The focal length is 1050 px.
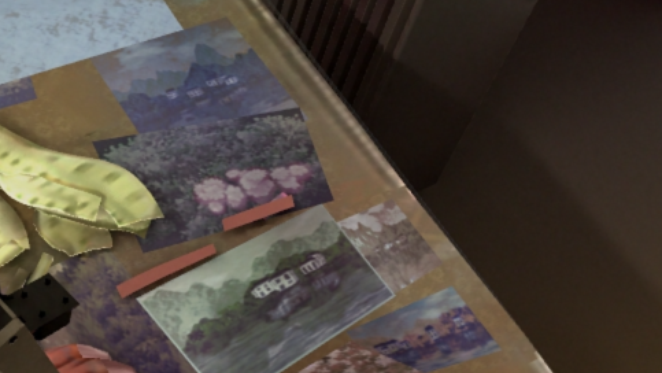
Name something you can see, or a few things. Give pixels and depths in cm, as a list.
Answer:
- yellow strip [51, 187]: 75.9 cm

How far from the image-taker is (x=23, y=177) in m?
0.759

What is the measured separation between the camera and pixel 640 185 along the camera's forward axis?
2.060 metres

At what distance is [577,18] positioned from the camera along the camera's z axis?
2.327 meters

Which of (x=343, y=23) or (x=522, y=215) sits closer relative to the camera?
(x=343, y=23)

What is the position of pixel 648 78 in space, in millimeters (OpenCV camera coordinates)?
(668, -227, 2262)

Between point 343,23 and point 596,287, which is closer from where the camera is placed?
point 343,23

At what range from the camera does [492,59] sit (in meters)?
1.643

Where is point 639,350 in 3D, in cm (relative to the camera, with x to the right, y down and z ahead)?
(52.0, 27.7, 181.7)

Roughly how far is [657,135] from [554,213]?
1.155 feet

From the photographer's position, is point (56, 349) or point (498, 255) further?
point (498, 255)

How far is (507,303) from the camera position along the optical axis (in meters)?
1.805

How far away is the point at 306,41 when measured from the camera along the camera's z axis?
1570 millimetres

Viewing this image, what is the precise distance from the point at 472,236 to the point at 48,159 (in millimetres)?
1195

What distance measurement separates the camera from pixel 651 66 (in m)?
2.290

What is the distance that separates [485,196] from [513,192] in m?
0.059

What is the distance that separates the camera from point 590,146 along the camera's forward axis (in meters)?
2.092

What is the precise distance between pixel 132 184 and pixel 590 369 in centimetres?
117.5
